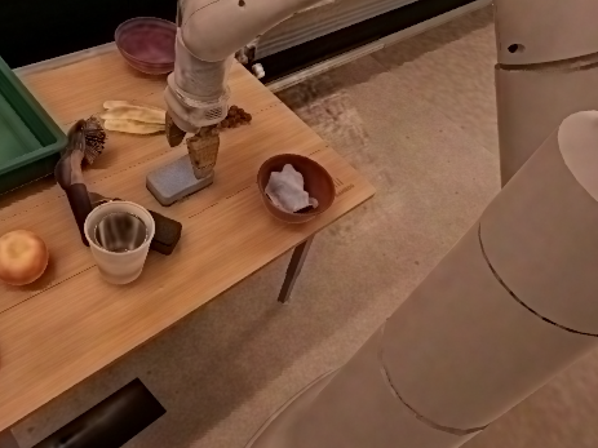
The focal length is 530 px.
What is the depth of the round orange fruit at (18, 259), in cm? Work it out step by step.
Physical size ≈ 7.8 cm
Edges: (18, 229), (18, 285)
Apparent size = 285 - 229 = 56 px
Depth = focal length · physical size / apparent size = 530 · 7.8 / 56 = 73.8 cm
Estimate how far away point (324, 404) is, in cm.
74.7
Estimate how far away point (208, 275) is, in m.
0.843
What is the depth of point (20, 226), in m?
0.822
